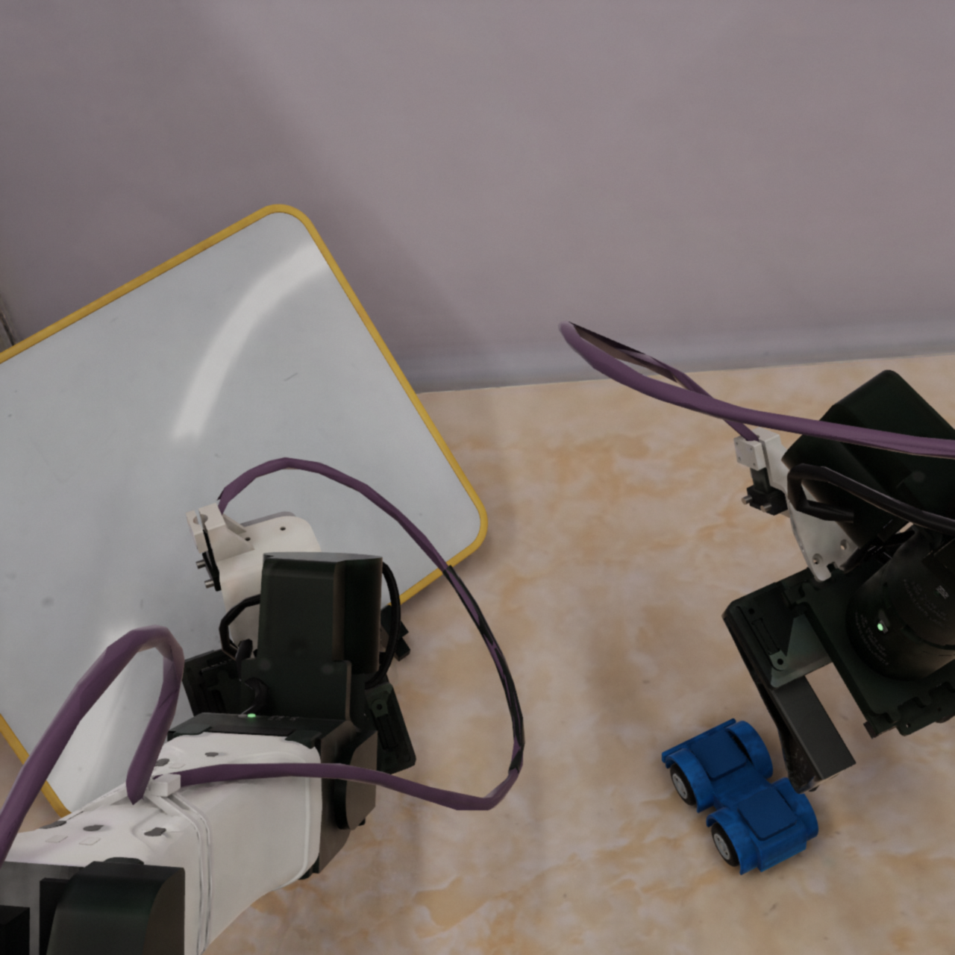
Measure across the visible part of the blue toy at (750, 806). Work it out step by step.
True size ≈ 9.3 cm
Endpoints: (700, 734), (786, 858)
Apparent size = √((786 - 700)² + (858 - 734)²) = 151 px
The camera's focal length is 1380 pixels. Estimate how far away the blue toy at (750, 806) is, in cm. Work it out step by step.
Depth = focal length × true size / apparent size = 1380 × 9.3 / 151 = 85.0 cm
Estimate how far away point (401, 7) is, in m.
0.949
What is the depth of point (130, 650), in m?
0.346
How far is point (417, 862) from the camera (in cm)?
84.9
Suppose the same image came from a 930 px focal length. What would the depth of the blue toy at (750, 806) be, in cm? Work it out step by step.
Depth = focal length × true size / apparent size = 930 × 9.3 / 151 = 57.3 cm
